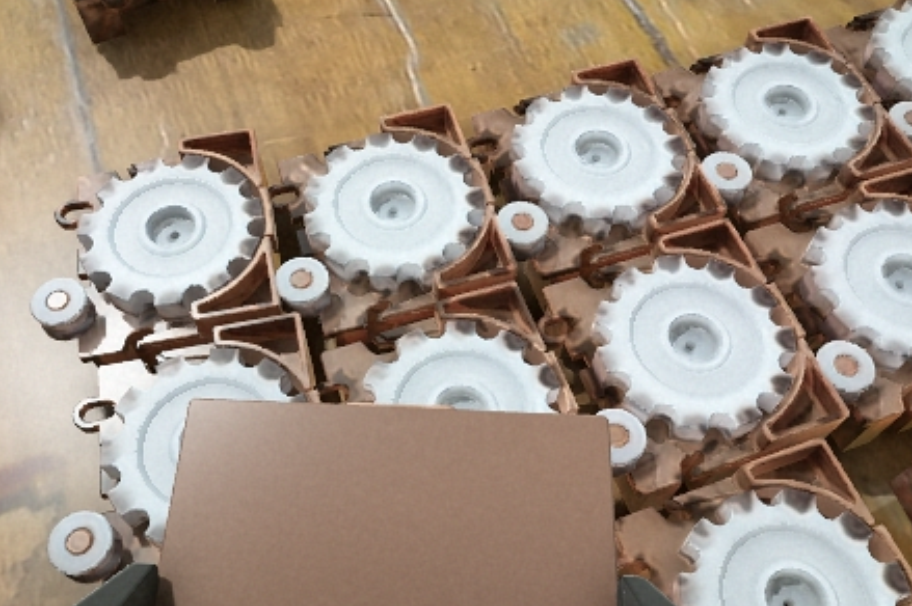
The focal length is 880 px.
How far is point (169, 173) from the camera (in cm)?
22.8
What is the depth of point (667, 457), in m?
0.198
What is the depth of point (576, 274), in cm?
22.8
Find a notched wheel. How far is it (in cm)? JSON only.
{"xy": [177, 233], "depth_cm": 22.5}
